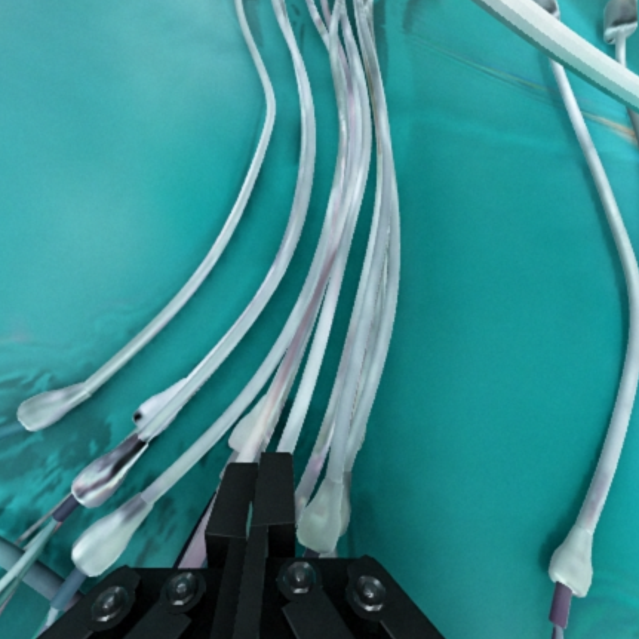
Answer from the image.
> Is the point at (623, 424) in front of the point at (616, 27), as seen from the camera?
Yes.
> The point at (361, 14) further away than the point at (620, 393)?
Yes.
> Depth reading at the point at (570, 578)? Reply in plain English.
Maybe 103 millimetres.
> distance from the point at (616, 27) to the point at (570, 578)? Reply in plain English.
My estimate is 336 millimetres.
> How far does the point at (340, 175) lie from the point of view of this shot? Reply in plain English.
Roughly 151 millimetres.
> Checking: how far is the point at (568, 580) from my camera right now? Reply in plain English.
Close to 102 millimetres.
